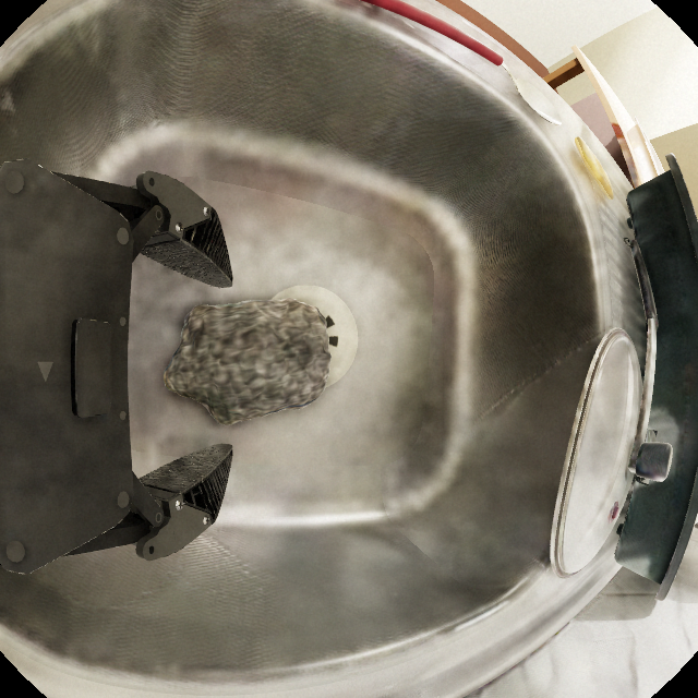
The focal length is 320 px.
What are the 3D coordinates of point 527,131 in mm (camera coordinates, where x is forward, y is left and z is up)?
(176, -136, 166)

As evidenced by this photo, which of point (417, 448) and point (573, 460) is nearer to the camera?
point (573, 460)

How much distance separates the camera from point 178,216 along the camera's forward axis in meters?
0.106

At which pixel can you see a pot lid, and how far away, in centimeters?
(616, 387), 16.8 centimeters

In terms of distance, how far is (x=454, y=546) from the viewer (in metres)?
0.201

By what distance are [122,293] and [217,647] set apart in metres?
0.149

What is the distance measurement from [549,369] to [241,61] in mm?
319

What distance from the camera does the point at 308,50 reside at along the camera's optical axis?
0.447 ft

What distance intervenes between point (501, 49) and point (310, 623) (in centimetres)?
40.4

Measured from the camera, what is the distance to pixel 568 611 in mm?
163

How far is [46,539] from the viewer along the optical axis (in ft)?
0.111

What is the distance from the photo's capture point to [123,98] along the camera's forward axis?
0.435 ft

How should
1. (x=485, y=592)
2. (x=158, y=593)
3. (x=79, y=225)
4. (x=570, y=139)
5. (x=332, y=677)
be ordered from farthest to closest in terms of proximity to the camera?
(x=570, y=139) → (x=485, y=592) → (x=158, y=593) → (x=332, y=677) → (x=79, y=225)

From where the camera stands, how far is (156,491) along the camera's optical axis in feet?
0.340

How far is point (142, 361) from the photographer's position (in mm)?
185

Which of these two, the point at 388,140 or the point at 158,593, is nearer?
the point at 158,593

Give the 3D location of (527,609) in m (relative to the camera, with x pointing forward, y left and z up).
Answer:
(0.147, -0.127, -0.186)

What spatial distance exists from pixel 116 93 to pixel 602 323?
0.386 m

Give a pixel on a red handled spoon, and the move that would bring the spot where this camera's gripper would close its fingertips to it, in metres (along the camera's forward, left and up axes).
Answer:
[542, 105], offset (-0.024, -0.231, 0.211)

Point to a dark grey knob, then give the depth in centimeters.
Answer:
[656, 460], 14.4 centimeters
